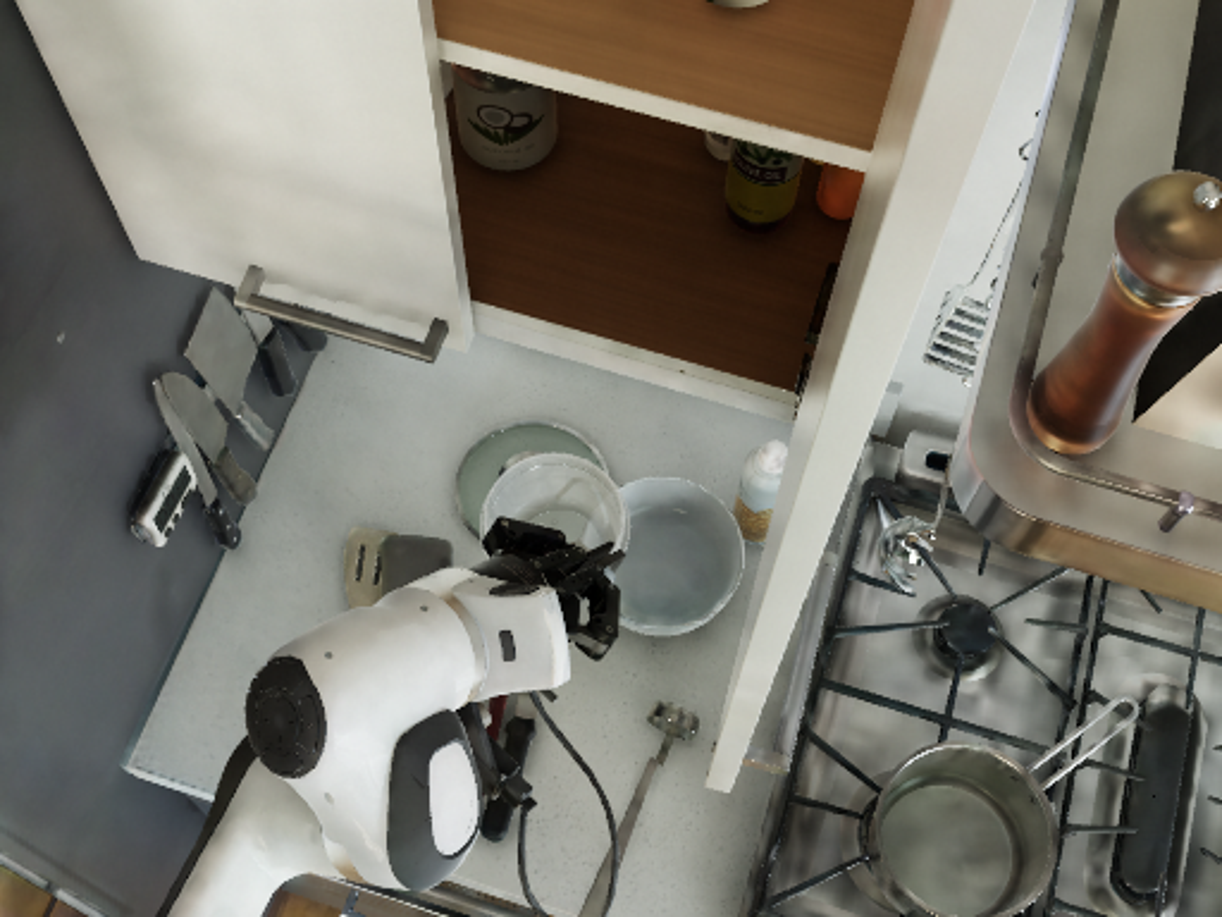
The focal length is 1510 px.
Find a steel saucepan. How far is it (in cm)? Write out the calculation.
Position in the image: (989, 844)
Endpoints: (995, 749), (1033, 900)
Size in pixels = √((1033 − 995)² + (900 − 749)²) = 156 px
Physical size ≈ 14.4 cm
Distance from the camera = focal length × physical size / size in pixels = 1510 × 14.4 / 156 = 139.4 cm
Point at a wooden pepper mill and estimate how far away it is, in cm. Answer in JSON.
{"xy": [1125, 311], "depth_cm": 74.7}
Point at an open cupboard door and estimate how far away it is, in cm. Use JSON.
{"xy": [924, 182], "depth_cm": 43.1}
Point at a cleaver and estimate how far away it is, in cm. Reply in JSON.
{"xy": [230, 342], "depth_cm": 150.9}
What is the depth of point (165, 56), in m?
1.005
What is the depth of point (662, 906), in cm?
154.5
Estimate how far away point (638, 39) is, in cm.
94.0
